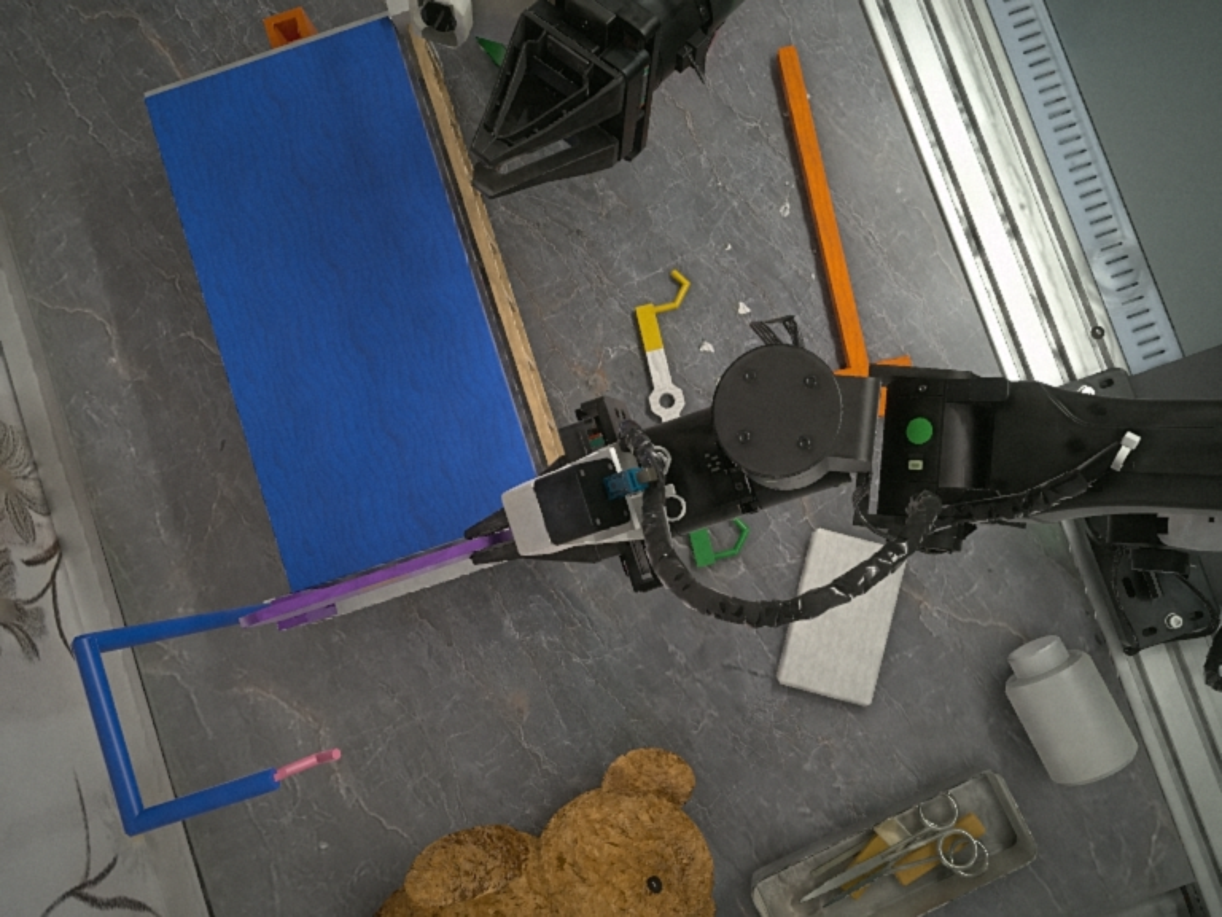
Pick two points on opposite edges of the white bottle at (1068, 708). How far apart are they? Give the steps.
Real span ~ 6.3 cm
Opposite edges: (1026, 731), (1107, 688)
Span in pixels = sqrt((1107 - 1026)**2 + (731 - 688)**2) = 92 px
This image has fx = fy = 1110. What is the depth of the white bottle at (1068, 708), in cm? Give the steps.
Distance = focal length * real span / span in pixels = 1110 * 6.3 / 92 = 76.0 cm
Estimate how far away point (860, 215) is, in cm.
86.4
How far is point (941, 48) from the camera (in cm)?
87.7
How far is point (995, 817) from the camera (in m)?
0.825
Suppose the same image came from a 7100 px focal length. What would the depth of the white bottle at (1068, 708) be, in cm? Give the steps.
Distance = focal length * real span / span in pixels = 7100 * 6.3 / 92 = 486.2 cm
